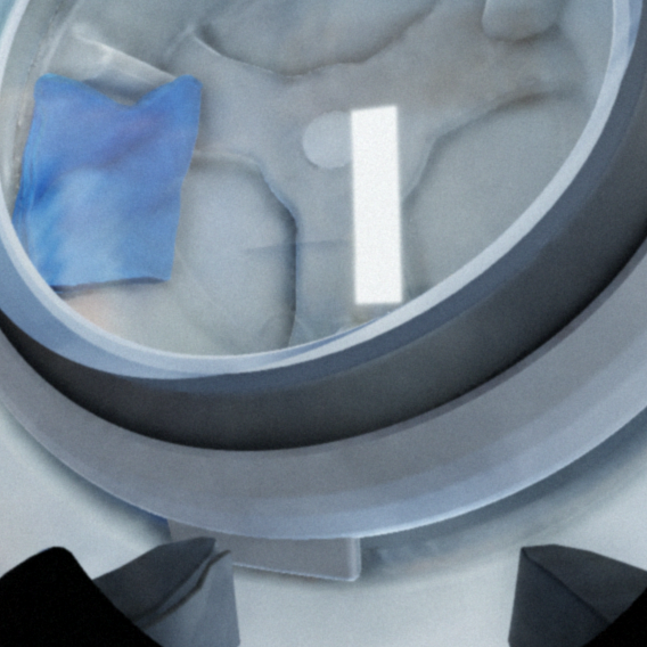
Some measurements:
(1) How far sideways must you move the gripper to be aligned with the point at 260,426?
Solution: 2 cm to the left
(2) Tell me the along-axis distance from the gripper's tips to the point at 260,426.
Solution: 1 cm
(3) Lateral shift needed to align the end effector with the point at 38,387?
Solution: 8 cm to the left
(4) Depth of the point at 38,387 from the viewer?
Solution: 9 cm
